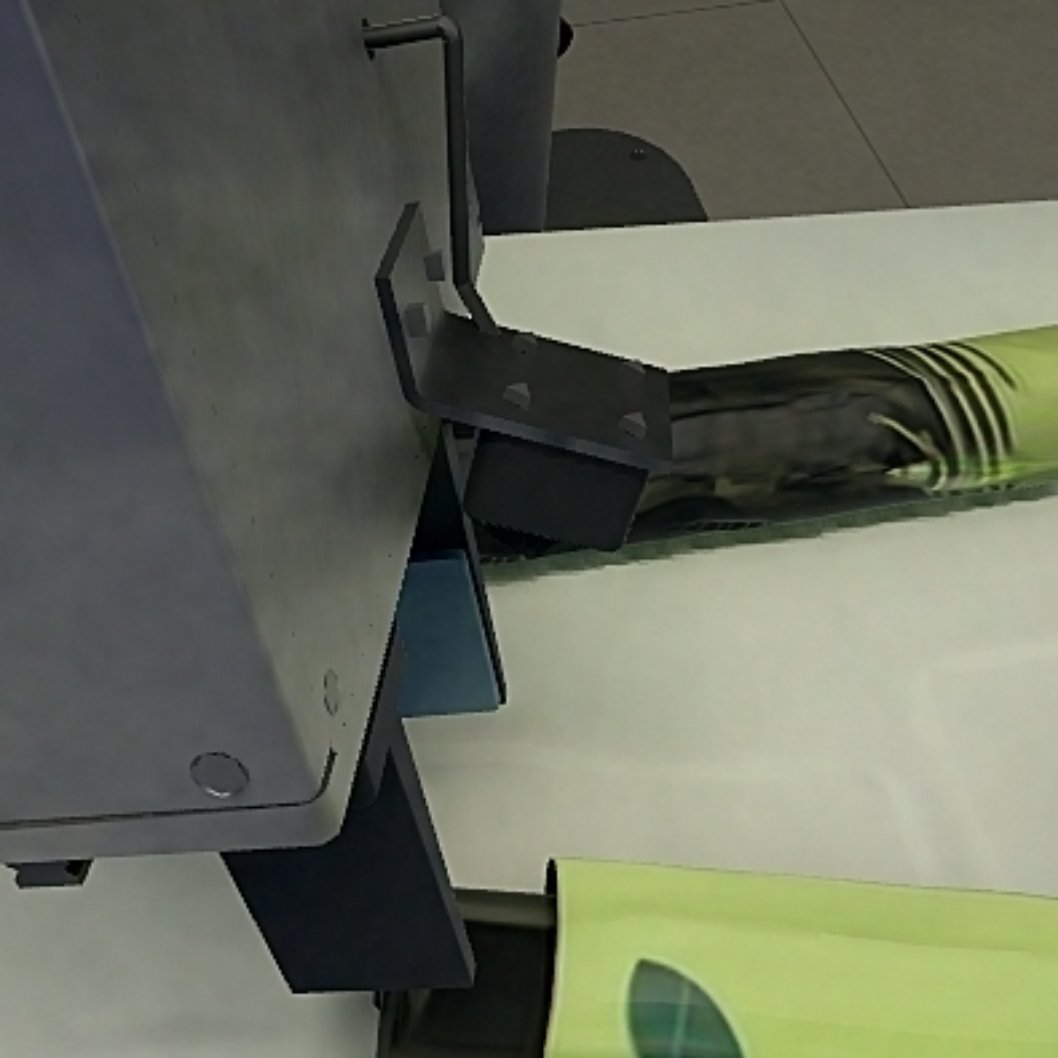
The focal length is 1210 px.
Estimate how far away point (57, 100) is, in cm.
7.7
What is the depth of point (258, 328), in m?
0.107
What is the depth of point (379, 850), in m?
0.172
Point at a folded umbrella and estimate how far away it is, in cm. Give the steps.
Pixel: (802, 459)
Endpoints: (863, 348), (885, 505)
Apparent size = sqrt((885 - 863)^2 + (505 - 348)^2) = 159 px
Physical size ≈ 4.3 cm
Depth = focal length * physical size / apparent size = 1210 * 4.3 / 159 = 32.7 cm
